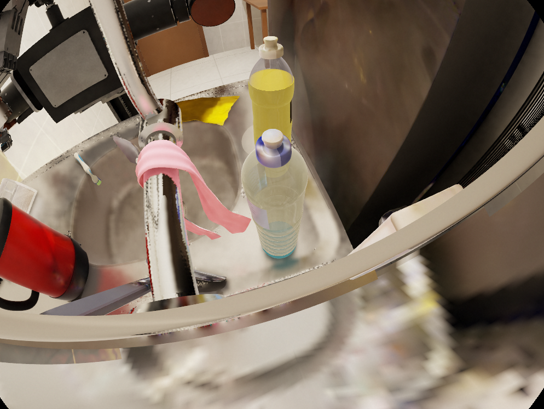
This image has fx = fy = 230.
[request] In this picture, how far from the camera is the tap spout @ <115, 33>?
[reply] 7.3 cm
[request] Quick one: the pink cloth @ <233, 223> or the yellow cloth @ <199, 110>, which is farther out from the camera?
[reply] the yellow cloth
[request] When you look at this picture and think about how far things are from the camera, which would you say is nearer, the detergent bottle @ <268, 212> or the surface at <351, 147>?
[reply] the detergent bottle @ <268, 212>
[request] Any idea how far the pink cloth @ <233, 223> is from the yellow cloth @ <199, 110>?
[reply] 42.4 cm
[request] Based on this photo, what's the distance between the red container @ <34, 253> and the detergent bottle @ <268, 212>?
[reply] 37.4 cm
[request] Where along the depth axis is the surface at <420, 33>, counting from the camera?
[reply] 16.5 cm
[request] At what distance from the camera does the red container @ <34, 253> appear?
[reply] 20.9 cm
